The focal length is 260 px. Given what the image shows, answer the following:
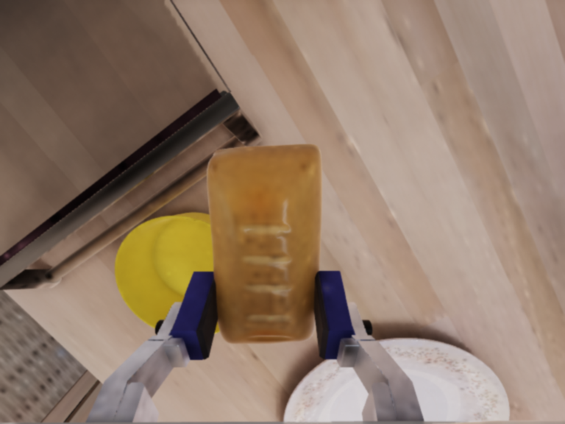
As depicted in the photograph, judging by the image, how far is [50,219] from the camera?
206 mm

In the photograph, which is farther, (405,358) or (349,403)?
(349,403)

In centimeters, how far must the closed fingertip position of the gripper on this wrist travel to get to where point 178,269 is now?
16.4

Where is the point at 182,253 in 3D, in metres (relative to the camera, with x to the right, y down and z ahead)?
(-0.101, 0.042, 0.258)

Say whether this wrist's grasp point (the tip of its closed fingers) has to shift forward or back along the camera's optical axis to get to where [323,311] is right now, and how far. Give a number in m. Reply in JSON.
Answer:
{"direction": "back", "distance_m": 0.028}

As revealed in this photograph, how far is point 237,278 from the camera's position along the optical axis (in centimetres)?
11.1

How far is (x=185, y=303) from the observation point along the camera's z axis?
0.11m

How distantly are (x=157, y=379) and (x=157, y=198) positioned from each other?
0.17 m

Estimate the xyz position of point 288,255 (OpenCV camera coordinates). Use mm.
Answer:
(3, 19, 109)

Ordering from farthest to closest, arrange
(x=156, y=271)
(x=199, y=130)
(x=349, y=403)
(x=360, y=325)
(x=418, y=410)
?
(x=349, y=403) > (x=156, y=271) > (x=199, y=130) > (x=360, y=325) > (x=418, y=410)

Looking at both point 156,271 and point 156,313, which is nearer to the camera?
point 156,313

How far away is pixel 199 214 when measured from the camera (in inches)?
9.08

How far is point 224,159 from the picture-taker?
11.0cm

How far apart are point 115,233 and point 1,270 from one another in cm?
9.0

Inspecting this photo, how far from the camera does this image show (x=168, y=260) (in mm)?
261

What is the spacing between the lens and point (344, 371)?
28.3 centimetres

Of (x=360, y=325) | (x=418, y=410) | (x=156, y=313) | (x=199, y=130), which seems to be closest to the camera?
(x=418, y=410)

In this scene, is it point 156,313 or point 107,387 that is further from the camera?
point 156,313

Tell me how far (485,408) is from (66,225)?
1.508 feet

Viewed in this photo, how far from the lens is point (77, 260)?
0.823 feet

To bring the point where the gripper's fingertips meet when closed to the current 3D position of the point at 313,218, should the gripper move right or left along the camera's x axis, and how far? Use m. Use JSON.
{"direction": "right", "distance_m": 0.022}

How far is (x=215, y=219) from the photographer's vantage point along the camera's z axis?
4.33 inches

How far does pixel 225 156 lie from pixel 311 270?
0.07 m

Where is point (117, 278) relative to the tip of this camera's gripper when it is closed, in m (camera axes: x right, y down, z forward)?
(-0.134, 0.021, 0.085)

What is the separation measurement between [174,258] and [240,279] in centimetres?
17.5

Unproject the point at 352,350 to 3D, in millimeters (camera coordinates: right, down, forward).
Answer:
(27, 53, 98)

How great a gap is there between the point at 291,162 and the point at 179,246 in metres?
0.19
